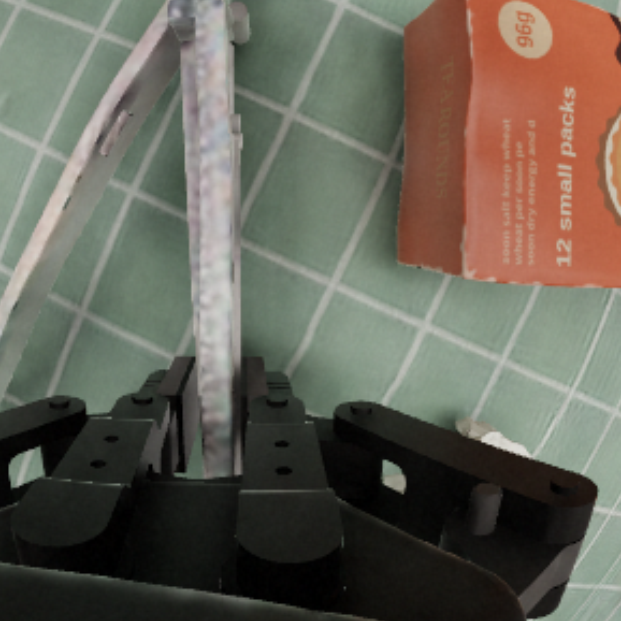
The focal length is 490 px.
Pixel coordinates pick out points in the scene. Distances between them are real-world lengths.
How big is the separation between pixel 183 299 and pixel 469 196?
0.100m

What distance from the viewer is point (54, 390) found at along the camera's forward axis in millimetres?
168

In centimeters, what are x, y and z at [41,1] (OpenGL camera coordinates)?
(-9.9, 11.3, -13.7)

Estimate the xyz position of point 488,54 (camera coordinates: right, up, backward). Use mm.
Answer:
(50, 66, -113)

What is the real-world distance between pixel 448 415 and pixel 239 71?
0.151m

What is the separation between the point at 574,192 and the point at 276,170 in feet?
0.319

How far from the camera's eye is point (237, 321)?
0.141 meters

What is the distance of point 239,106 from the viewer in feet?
0.512

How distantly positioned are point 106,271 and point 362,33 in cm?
12.6

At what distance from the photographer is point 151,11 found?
144mm

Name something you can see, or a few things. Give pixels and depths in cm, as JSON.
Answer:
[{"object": "snack box", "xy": [617, 194], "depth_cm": 12.7}, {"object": "folding stand", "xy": [213, 147], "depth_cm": 10.2}]

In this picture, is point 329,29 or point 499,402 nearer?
point 329,29

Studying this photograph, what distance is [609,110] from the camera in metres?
0.121

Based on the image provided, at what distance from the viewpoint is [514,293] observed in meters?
0.183

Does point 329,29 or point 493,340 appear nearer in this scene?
point 329,29

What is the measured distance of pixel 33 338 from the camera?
16.3 centimetres

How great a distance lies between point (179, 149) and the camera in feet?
0.513

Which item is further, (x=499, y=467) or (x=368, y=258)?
(x=368, y=258)
